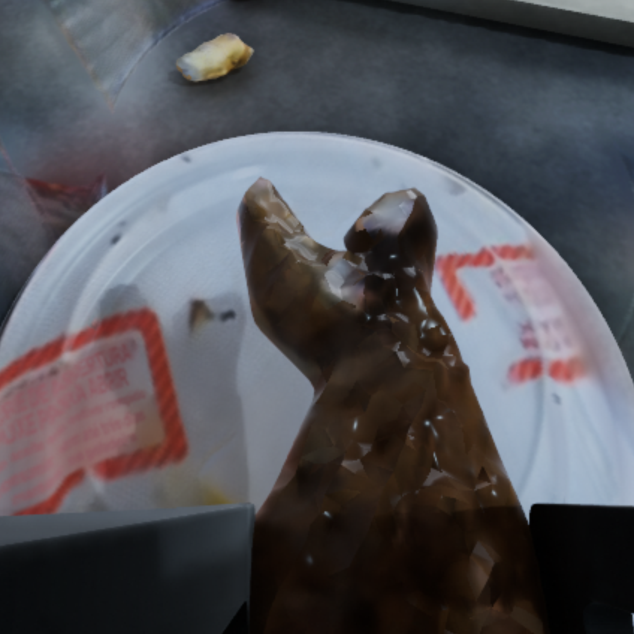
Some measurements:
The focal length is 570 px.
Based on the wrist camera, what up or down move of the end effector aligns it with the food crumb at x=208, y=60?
up: 0.115 metres
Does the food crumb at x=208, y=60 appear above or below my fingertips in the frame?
above
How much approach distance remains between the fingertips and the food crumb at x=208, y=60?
~0.121 metres
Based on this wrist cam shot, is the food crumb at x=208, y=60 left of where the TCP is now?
yes
